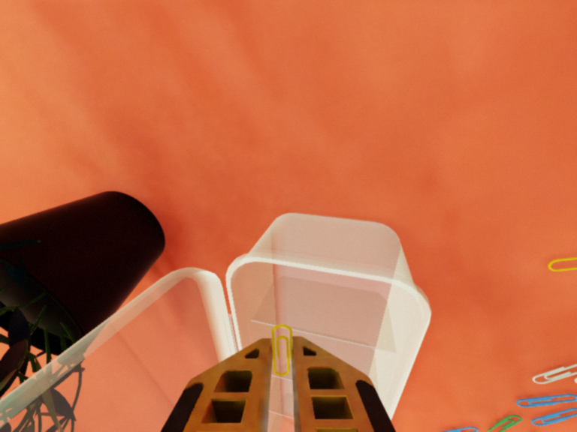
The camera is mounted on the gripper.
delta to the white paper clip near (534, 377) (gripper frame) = Right by 165 mm, down by 68 mm, forward by 25 mm.
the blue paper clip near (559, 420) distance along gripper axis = 18 mm.
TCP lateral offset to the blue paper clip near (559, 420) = Right by 195 mm.
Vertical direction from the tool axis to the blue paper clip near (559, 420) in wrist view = Down.
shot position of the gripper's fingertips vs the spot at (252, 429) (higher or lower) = Higher.
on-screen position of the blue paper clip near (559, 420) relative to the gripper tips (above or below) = Below.
